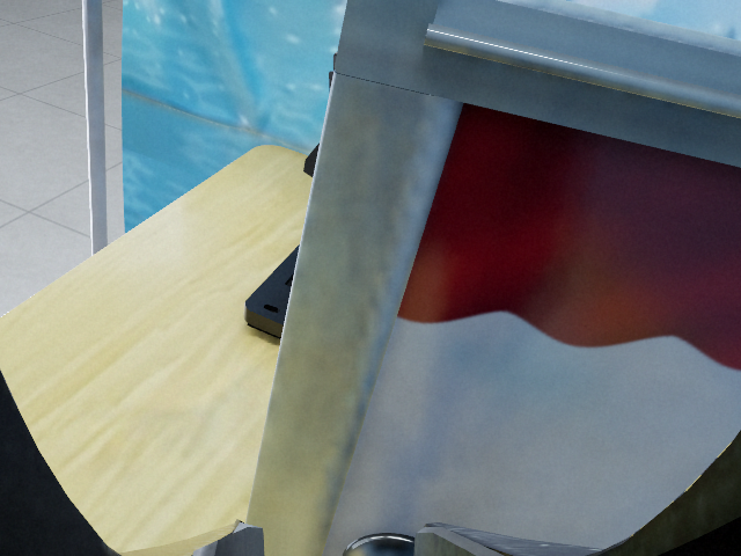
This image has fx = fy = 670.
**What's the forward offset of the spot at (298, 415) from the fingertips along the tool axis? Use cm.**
0.8 centimetres

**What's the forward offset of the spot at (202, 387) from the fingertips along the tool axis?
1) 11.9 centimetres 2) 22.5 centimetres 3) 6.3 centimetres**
2

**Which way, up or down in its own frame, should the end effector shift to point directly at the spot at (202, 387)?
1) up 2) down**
2

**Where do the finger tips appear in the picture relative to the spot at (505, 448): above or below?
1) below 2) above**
1

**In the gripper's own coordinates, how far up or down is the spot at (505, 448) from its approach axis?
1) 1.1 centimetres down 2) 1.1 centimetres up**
2

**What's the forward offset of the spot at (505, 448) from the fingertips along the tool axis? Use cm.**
0.5 centimetres

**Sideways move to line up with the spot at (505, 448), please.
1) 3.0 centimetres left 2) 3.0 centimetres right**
2

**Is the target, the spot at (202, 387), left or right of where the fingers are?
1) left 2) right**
1

